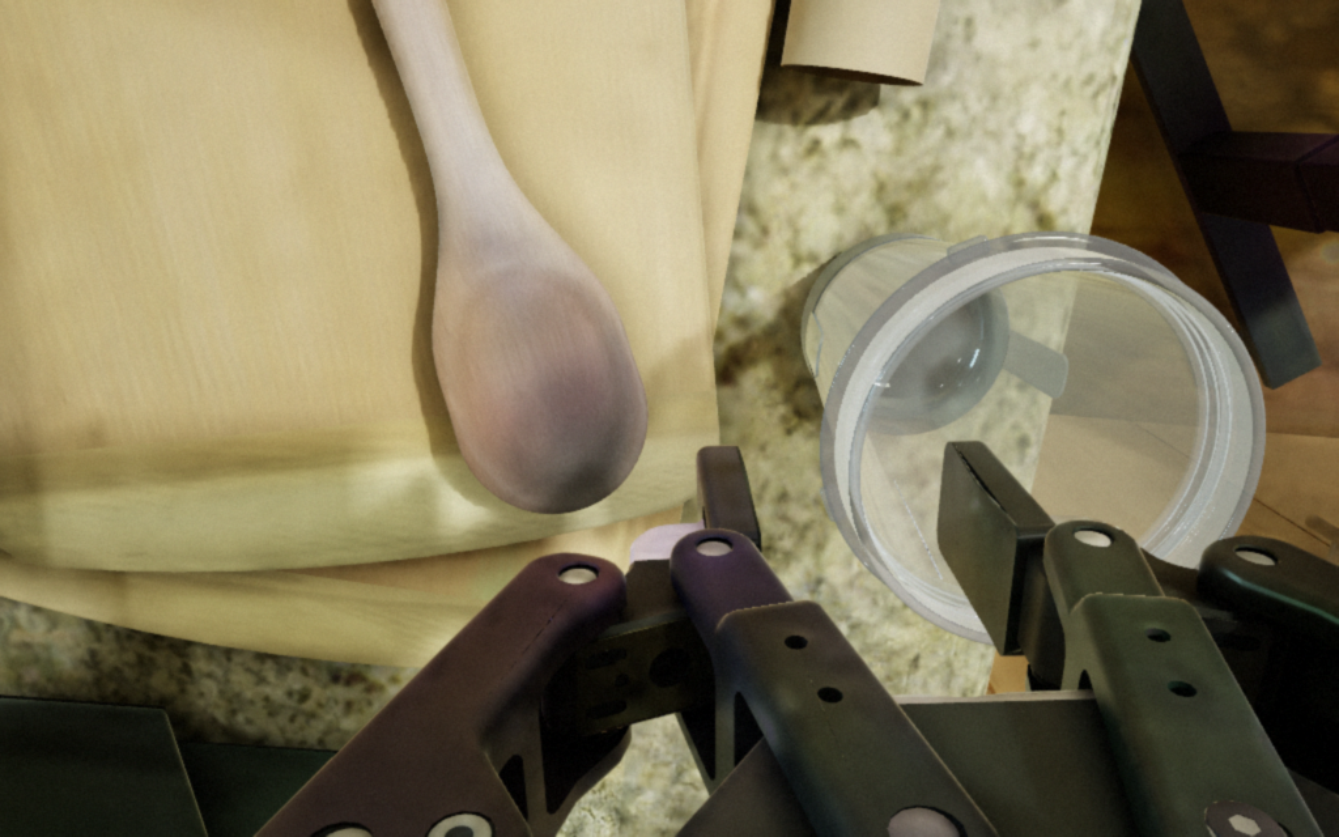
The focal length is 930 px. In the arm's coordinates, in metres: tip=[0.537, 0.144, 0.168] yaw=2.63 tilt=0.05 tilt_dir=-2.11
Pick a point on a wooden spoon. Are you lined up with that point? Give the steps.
Wooden spoon: pixel (501, 326)
Going straight down, the gripper lands at: (740, 296)
Gap right in the picture ≈ -0.086 m
Gap up in the picture ≈ 0.001 m
Picture right, in the arm's axes = (cos(yaw), sin(yaw)) = (cos(2.63), sin(2.63)) = (-0.872, 0.490)
Picture up, in the arm's axes = (-sin(yaw), cos(yaw)) = (-0.490, -0.872)
Move = gap right × picture right + gap up × picture up = -0.086 × (-0.872, 0.490) + 0.001 × (-0.490, -0.872) = (0.075, -0.043) m
Target = tip + move = (0.537, 0.144) + (0.075, -0.043) = (0.612, 0.101) m
Length of the move = √(0.075² + (-0.043)²) = 0.086 m
Lined up (within 0.02 m)? 0.086 ≥ 0.02, so no
